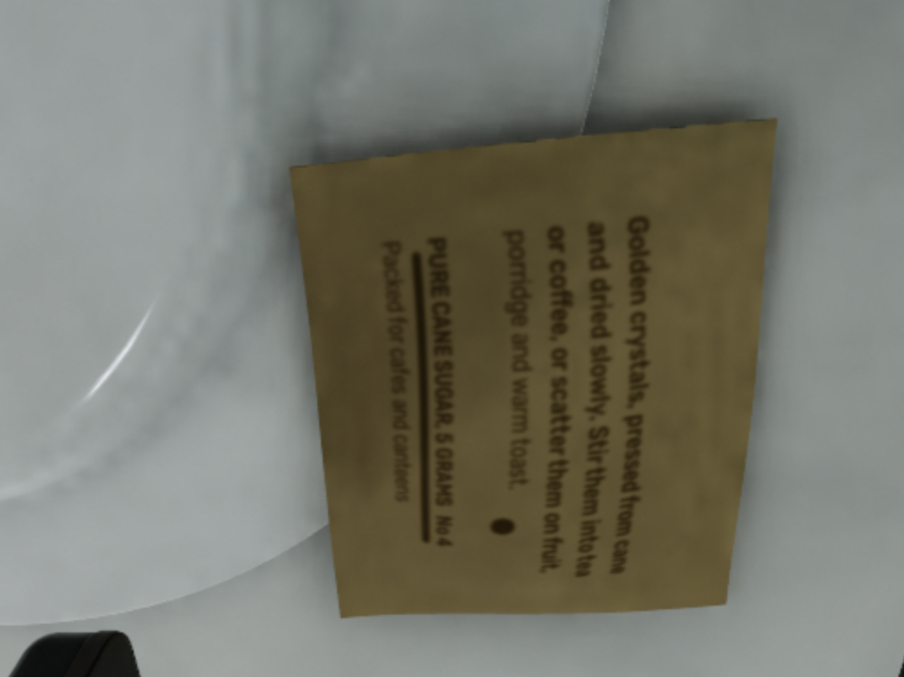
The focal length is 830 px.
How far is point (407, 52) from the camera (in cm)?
7.7
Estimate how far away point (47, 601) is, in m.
0.12
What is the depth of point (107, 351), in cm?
8.4
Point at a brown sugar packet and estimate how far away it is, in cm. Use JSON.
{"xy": [505, 353], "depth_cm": 8.6}
